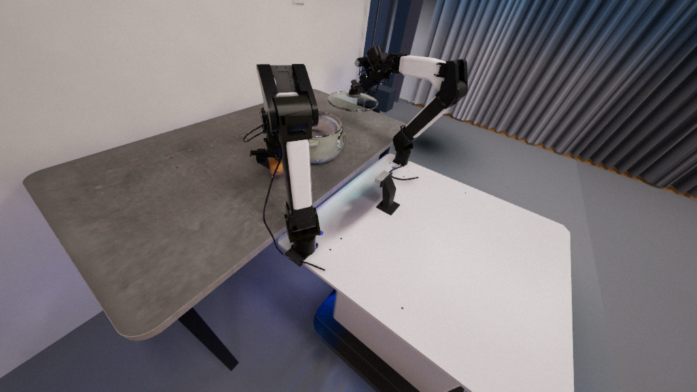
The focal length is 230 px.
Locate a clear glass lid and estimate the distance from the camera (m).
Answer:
(335, 99), 1.034 m

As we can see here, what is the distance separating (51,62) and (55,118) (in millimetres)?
169

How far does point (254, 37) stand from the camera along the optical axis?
44.84 inches

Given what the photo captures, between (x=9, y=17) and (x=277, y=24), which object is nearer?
(x=9, y=17)

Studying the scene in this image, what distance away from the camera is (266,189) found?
2.660 feet

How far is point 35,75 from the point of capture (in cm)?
67.2

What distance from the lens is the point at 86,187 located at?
2.384 feet

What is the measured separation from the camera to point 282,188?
2.698 ft

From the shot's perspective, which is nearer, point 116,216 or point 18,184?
point 116,216

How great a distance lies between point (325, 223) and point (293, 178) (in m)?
0.279

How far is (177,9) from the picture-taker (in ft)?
2.819

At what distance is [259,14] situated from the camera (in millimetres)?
1109

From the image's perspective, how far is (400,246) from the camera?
67.7cm

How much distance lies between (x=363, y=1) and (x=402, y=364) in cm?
218.5

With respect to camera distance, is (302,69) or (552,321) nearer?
(302,69)

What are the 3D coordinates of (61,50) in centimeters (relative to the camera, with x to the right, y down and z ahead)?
(-85.5, -43.5, 68.8)

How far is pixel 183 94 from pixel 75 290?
97.5 cm

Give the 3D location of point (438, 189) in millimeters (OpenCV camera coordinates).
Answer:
(351, -25, 899)
